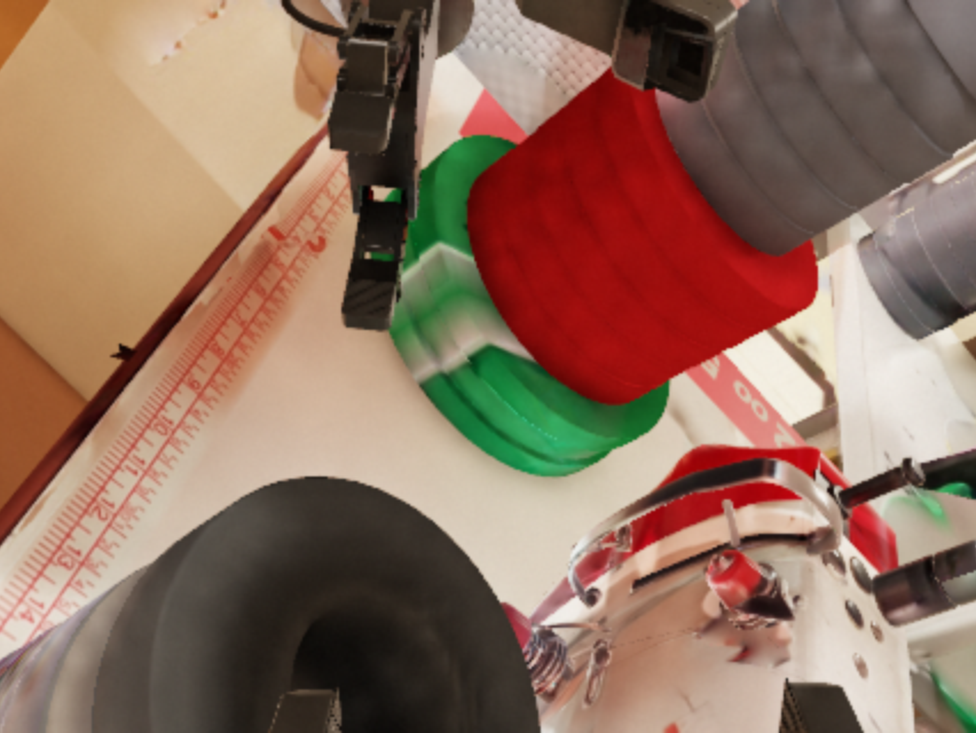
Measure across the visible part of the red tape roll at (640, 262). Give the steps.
True size: about 15.9 cm
Edge pixels: (534, 132), (716, 354)
Apparent size = sqrt((716 - 534)^2 + (354 - 132)^2) = 287 px
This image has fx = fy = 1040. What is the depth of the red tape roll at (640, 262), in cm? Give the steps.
Depth = focal length * true size / apparent size = 1040 * 15.9 / 287 = 57.6 cm
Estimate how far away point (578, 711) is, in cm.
34.2
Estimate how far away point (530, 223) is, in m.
0.558
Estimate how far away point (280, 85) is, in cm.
101.8
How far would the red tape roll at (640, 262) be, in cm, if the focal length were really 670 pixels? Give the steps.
Depth = focal length * true size / apparent size = 670 * 15.9 / 287 = 37.1 cm
